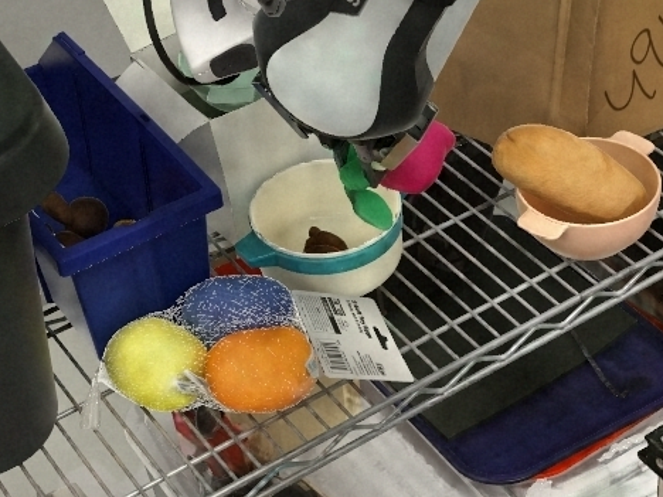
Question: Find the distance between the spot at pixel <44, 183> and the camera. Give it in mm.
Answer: About 925mm from the camera.

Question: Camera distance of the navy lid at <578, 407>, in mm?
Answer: Roughly 1589mm from the viewpoint.

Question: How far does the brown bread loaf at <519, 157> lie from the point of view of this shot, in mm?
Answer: It's about 1182mm away.

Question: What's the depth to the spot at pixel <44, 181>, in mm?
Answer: Approximately 925mm.

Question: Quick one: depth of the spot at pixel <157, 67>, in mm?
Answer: I'd say 1284mm.

